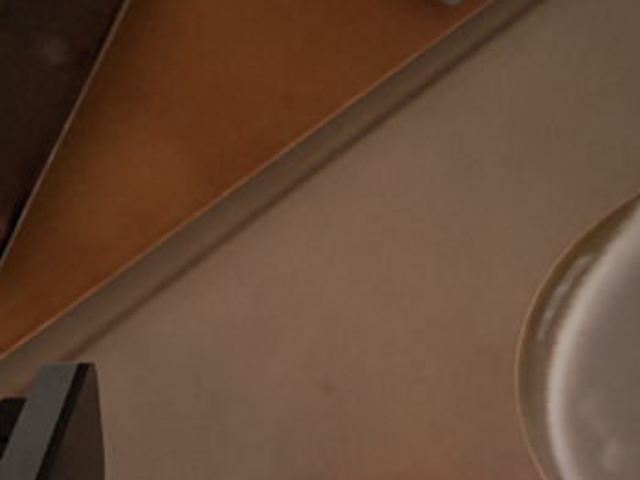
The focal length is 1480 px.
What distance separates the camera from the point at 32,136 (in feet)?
1.145

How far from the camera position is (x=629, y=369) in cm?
36.8

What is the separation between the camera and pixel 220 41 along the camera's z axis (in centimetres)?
37.4

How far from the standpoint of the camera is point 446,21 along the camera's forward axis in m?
0.378

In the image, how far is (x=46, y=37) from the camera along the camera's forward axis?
1.144 feet

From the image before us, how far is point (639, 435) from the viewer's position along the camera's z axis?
14.52 inches

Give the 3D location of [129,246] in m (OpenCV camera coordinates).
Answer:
(-0.048, 0.002, 0.376)

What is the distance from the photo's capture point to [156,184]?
1.230 ft

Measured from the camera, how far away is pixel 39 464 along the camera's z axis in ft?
0.583

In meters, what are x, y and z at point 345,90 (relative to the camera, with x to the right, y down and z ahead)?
(0.007, -0.038, 0.377)

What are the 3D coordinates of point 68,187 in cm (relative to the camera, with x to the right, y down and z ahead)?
(-6.3, -1.3, 37.3)

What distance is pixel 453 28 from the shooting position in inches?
15.03
